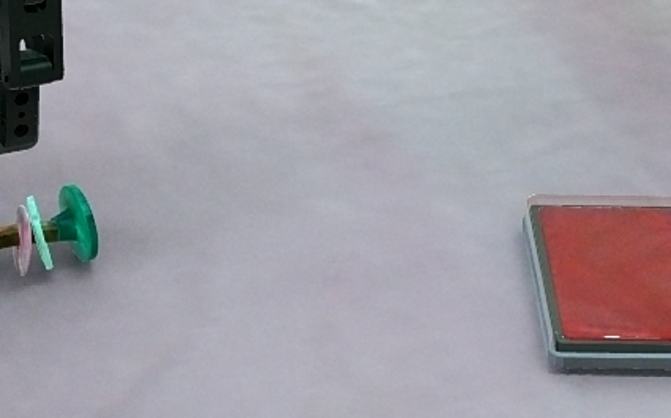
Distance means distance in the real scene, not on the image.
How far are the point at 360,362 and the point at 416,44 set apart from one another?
29.6 centimetres

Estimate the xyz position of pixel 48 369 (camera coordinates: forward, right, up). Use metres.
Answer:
(1.550, -0.131, -0.073)

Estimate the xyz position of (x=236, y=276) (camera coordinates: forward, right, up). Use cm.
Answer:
(162.2, -4.7, -3.2)

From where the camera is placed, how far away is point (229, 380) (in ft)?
5.088

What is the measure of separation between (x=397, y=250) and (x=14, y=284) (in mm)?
187

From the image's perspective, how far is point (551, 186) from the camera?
170.6cm

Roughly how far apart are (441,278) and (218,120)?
0.175m

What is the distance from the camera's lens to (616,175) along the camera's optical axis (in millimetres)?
1718

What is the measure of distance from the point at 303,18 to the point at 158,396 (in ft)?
1.174

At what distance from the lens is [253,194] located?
1684 millimetres

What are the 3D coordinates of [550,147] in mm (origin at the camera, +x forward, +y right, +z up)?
(1737, 109, 31)

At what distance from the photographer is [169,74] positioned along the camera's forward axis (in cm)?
177.7

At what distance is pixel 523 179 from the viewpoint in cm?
171.0

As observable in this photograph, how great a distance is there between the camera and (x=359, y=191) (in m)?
1.692

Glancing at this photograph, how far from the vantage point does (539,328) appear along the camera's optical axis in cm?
160.0

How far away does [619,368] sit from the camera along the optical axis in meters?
1.569
